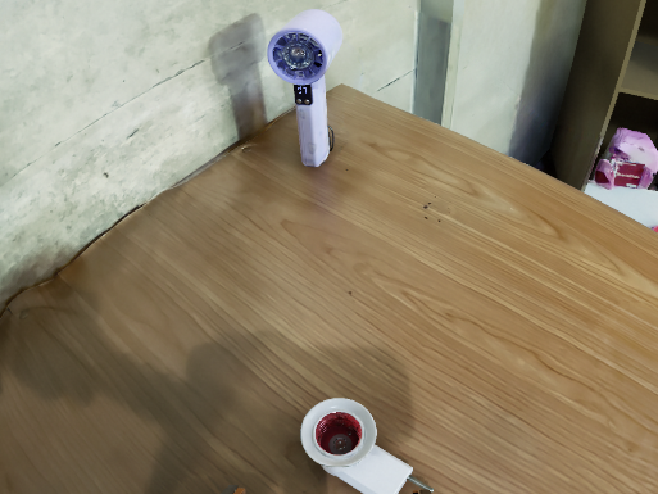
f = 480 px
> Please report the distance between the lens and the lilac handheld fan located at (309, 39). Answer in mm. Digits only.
393
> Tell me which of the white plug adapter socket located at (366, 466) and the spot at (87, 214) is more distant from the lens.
spot at (87, 214)
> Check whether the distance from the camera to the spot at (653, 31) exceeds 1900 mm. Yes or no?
no
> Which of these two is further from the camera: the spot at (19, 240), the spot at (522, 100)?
spot at (522, 100)
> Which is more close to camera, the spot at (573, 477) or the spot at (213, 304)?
spot at (573, 477)
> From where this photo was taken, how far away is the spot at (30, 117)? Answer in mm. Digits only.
344
